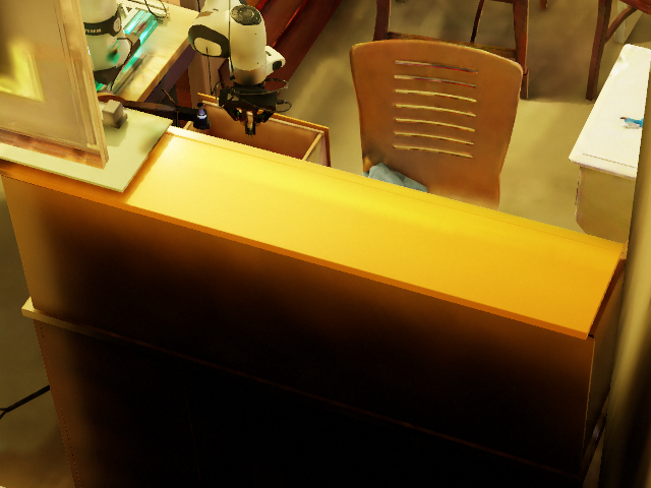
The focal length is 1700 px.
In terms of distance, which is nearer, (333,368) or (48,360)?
(333,368)

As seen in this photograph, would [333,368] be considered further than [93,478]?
No

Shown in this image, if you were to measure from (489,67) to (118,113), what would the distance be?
1131 millimetres

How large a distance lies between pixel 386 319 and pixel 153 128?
2.078 feet

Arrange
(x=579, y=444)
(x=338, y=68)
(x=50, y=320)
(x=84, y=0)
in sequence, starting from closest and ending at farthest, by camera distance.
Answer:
(x=579, y=444) < (x=50, y=320) < (x=84, y=0) < (x=338, y=68)

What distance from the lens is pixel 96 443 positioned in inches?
158.25

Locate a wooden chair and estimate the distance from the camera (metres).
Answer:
(459, 182), 4.393 metres

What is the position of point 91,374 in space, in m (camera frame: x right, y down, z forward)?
(-0.527, 0.294, 3.817)

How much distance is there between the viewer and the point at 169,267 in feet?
11.207

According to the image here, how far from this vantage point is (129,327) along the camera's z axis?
3621 millimetres

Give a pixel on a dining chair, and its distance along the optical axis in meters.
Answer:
(592, 82), 5.245 meters

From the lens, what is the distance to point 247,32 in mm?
3812

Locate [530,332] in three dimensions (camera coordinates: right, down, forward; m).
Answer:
(0.375, 0.163, 3.108)

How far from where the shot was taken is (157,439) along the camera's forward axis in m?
3.896

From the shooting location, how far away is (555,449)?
331.8 centimetres

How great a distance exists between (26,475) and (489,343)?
1.666 metres

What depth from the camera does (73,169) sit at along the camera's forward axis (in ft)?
11.074

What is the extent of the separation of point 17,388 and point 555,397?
1871mm

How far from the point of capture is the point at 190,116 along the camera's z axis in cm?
377.2
